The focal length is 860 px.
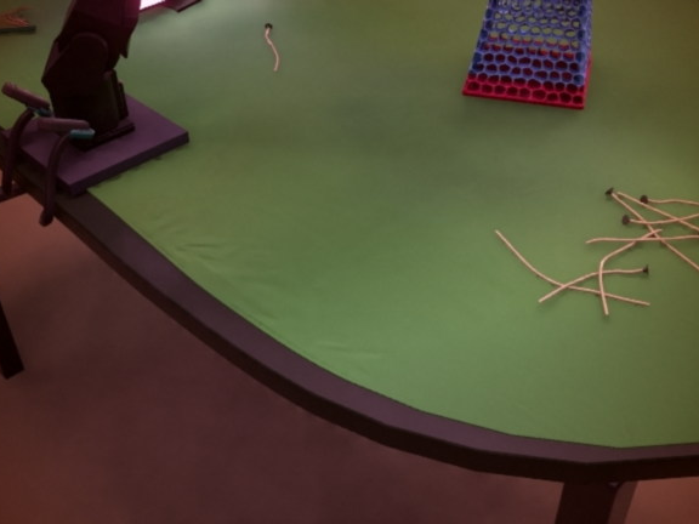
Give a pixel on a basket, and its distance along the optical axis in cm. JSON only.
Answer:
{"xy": [505, 80], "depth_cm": 100.8}

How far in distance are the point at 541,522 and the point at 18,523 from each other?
0.861 m

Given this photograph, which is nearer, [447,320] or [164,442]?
[447,320]

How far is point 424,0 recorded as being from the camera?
1.199 metres

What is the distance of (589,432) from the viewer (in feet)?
2.000

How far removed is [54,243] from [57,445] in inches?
24.11

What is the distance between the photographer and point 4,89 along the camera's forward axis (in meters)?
0.857

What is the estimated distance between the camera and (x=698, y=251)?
0.765 meters

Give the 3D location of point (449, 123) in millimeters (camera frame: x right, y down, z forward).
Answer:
(109, -151, 941)

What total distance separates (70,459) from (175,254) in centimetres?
90.0

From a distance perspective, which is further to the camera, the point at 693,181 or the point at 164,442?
the point at 164,442

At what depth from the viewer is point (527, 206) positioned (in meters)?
0.820

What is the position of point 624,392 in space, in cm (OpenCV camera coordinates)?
(20.3, 9.6, 63.8)

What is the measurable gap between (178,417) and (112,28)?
3.097ft

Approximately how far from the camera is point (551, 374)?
653 millimetres

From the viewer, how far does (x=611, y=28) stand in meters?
1.123

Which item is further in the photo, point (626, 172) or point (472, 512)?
point (472, 512)

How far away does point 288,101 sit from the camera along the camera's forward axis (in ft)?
3.226
